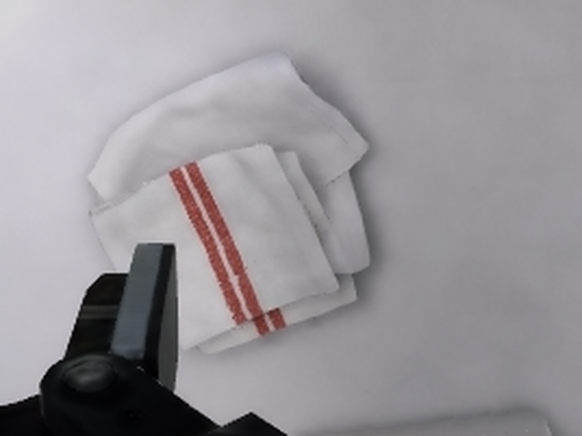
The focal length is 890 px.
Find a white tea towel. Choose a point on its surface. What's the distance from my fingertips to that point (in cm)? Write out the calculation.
Where the fingertips would meet: at (409, 264), depth ~ 16.3 cm
White tea towel: at (239, 272), depth ~ 73.6 cm
Ahead = object depth - fingertip depth = 73.6 - 16.3 = 57.3 cm
Right of the fingertips ~ -0.2 cm
Down from the fingertips ~ 11.7 cm
Distance = sqrt(ahead**2 + right**2 + down**2) = sqrt(57.3**2 + (-0.2)**2 + 11.7**2) = 58.5 cm
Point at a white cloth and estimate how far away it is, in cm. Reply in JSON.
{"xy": [157, 148], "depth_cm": 74.7}
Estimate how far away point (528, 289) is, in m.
0.73
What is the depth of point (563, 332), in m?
0.73
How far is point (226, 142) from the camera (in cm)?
73.6
